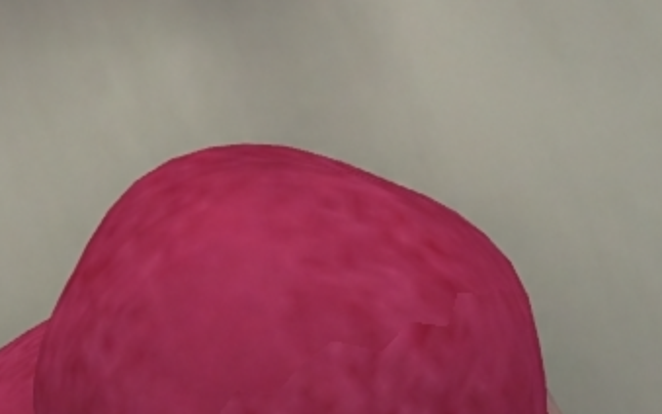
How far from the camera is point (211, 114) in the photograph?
0.190 meters

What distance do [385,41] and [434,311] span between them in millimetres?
91

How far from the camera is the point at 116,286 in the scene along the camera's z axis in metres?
0.110

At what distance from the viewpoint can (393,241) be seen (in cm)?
10.6

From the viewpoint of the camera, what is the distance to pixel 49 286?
0.621 feet

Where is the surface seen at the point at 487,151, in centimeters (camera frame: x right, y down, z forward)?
(1.8, -0.6, 19.1)

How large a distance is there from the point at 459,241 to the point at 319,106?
0.265 feet

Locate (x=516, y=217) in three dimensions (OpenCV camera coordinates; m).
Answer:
(0.021, 0.001, 0.191)

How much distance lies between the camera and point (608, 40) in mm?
191

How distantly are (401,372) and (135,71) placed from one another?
95mm

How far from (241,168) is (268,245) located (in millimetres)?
11

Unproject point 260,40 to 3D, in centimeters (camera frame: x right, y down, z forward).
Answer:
(-0.8, -1.9, 19.0)

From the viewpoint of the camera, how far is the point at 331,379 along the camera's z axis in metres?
0.101

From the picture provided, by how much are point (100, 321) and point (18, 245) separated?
0.270 ft

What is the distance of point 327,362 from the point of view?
0.331 ft

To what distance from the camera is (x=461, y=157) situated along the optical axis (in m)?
0.191

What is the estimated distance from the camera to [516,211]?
19.1 cm
